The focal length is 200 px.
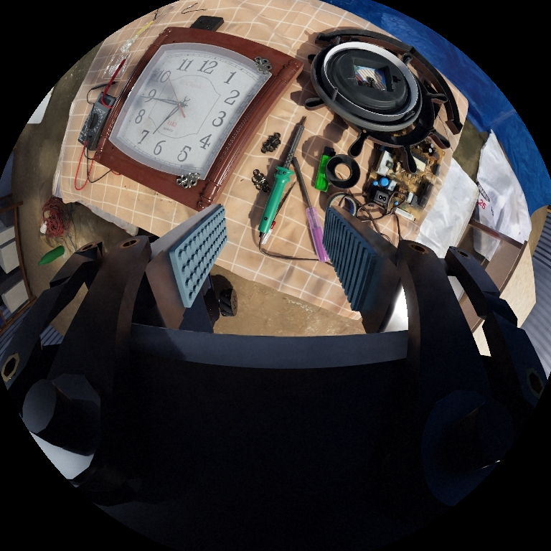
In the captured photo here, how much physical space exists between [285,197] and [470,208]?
133.4 centimetres

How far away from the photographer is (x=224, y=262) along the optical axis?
392 millimetres

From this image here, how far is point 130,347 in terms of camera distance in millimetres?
24

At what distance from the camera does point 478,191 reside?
2.409 feet

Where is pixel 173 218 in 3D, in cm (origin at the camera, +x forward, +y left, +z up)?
(34.1, 19.4, 10.9)

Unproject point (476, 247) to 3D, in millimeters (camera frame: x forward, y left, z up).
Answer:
(890, -1405, 193)

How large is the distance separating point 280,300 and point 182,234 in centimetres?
105.1

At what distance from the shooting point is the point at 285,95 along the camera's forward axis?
246mm

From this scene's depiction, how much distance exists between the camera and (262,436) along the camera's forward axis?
0.014 metres

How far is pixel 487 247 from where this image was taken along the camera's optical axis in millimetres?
812

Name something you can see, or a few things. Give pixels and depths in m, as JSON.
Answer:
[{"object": "purple screwdriver", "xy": [317, 232], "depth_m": 0.342}, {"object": "green soldering iron", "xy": [267, 218], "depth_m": 0.323}, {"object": "brown square wall clock", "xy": [209, 123], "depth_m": 0.241}]

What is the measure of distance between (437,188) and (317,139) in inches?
10.90

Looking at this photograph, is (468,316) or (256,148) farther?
(468,316)

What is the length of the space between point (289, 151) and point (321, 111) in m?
0.099

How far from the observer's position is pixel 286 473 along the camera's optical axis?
1.1 centimetres

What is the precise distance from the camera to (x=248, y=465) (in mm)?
12

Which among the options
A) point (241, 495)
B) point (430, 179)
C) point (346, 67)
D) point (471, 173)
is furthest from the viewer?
point (471, 173)
